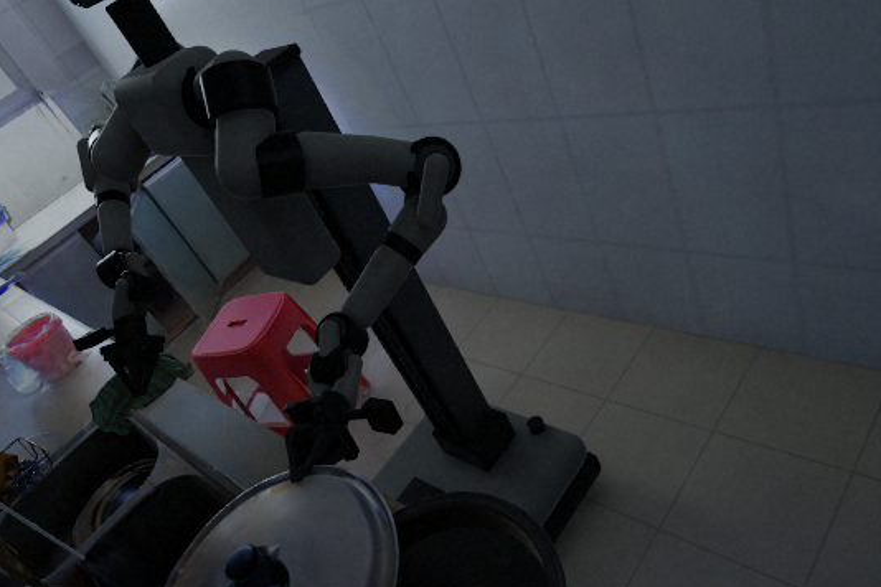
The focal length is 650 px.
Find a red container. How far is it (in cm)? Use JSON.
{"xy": [55, 361], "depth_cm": 159.6}
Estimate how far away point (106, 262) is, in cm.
121.0
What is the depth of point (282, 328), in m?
2.020
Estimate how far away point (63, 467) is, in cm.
134.3
